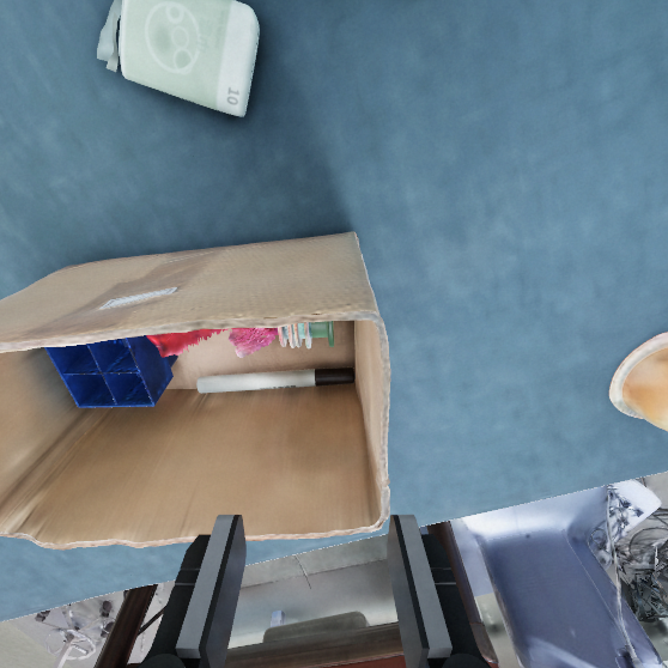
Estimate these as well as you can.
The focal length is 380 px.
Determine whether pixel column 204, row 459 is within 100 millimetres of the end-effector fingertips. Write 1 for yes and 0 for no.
0
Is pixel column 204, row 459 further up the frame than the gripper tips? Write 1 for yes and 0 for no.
1
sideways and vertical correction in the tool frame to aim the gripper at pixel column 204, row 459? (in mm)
Left: 83 millimetres, then down: 85 millimetres
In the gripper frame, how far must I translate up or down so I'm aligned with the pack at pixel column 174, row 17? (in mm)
Up: 179 millimetres
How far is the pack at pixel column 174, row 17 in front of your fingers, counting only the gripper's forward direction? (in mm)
200 millimetres
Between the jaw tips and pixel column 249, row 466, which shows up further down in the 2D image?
The jaw tips
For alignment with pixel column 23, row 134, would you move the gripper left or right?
Left
